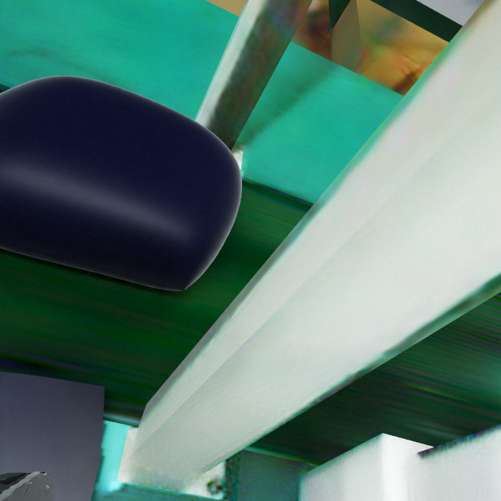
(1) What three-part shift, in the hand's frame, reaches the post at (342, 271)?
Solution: 2.3 cm right, 2.5 cm up and 8.7 cm forward to get there.
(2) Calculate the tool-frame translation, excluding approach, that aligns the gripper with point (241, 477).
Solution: Slide 1.8 cm left and 18.6 cm down.
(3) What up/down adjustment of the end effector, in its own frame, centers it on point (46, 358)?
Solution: The TCP, moving up or down in the end effector's frame to center on point (46, 358), needs to go 8.0 cm down.
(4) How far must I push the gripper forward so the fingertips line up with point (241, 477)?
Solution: 32.7 cm more.
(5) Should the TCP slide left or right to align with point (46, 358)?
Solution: Left for point (46, 358).
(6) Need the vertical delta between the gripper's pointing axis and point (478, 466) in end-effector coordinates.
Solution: Nudge it 10.5 cm down.
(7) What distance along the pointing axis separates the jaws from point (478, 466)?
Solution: About 19.3 cm.
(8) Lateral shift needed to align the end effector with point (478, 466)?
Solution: For point (478, 466): 12.6 cm right.
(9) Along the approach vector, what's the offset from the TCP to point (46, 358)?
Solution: About 32.8 cm.
